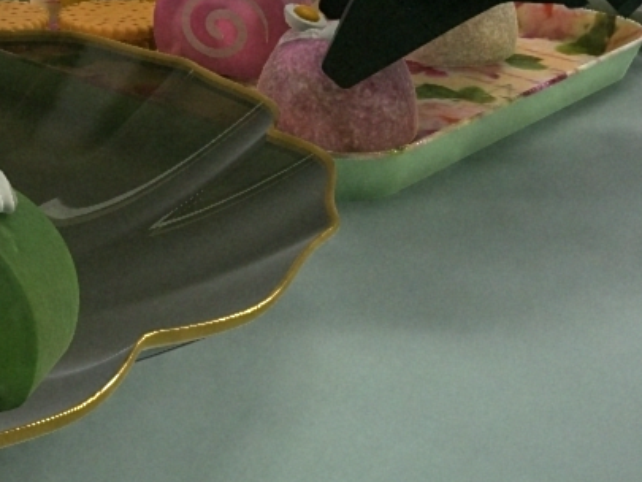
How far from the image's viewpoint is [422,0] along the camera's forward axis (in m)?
0.343

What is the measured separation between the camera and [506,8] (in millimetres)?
483

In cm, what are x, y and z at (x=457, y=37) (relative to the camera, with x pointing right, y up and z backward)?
(5.4, 8.1, -47.4)

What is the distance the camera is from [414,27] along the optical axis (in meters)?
0.347

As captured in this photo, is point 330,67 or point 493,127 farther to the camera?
point 493,127

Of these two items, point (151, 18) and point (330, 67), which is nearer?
point (330, 67)

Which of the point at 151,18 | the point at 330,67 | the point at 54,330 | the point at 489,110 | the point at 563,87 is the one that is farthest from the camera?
the point at 151,18

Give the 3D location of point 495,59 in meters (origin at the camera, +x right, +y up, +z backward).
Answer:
(0.070, 0.073, -0.483)

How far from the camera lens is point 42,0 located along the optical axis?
0.546 m

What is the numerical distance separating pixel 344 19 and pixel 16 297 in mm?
164

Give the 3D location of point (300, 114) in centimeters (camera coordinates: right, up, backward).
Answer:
(-0.7, 4.0, -38.0)

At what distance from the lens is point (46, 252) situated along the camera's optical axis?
236 mm

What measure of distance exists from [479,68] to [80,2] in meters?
0.175

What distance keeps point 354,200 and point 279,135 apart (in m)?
0.061

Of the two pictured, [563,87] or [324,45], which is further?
[563,87]

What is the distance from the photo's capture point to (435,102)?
0.440 meters

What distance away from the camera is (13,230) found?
22.8cm

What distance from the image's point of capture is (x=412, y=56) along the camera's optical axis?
482 mm

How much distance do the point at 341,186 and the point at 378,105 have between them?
35 mm

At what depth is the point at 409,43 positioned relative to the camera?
0.350 metres

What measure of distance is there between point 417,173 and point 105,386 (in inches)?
7.86

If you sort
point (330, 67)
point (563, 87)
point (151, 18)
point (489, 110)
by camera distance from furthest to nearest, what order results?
point (151, 18) → point (563, 87) → point (489, 110) → point (330, 67)

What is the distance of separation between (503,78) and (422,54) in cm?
3.4
